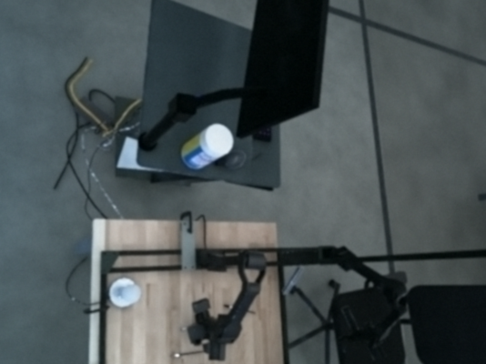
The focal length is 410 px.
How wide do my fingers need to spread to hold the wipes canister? ~0.10 m
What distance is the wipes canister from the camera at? ~1.33 m
